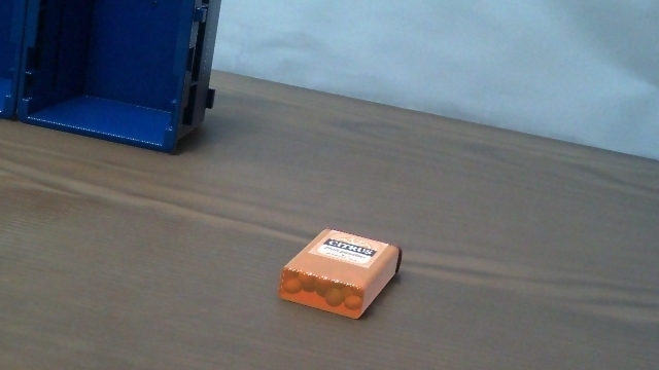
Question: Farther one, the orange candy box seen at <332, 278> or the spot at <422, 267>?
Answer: spot at <422, 267>

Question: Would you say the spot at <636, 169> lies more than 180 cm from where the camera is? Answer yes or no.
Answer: no

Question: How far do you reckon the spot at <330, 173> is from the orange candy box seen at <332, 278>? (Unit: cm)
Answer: 20.7

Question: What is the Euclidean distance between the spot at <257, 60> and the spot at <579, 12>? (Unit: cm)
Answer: 24.8

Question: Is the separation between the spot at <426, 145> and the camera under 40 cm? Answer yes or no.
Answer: no

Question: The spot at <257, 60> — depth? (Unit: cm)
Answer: 90.2

